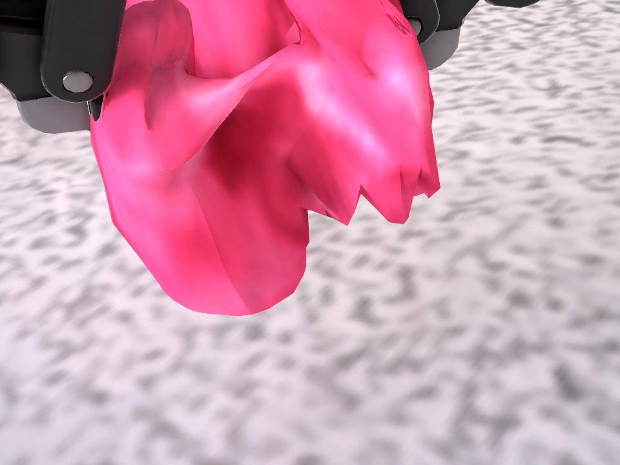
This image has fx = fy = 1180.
viewer distance to the point at <360, 15> = 7 inches.
the point at <128, 218> depth from viewpoint = 8 inches.
